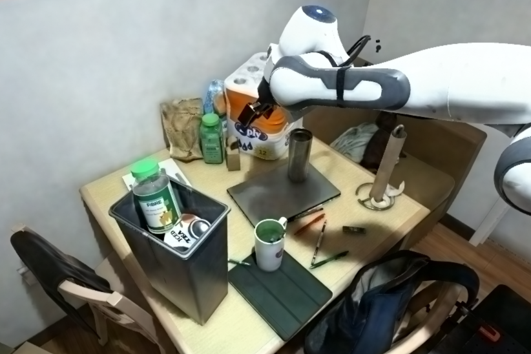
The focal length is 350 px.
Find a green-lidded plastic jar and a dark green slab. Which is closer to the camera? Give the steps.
Green-lidded plastic jar: at (154, 197), depth ≈ 73.8 cm
Dark green slab: at (286, 286), depth ≈ 98.1 cm
Comparison: 73.8 < 98.1
Closer to the camera: green-lidded plastic jar
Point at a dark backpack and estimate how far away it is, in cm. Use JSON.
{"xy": [387, 292], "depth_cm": 90.8}
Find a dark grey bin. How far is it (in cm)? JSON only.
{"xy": [194, 293], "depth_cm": 77.8}
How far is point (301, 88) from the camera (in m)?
0.592
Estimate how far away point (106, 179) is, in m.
1.325
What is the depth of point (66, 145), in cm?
117.1
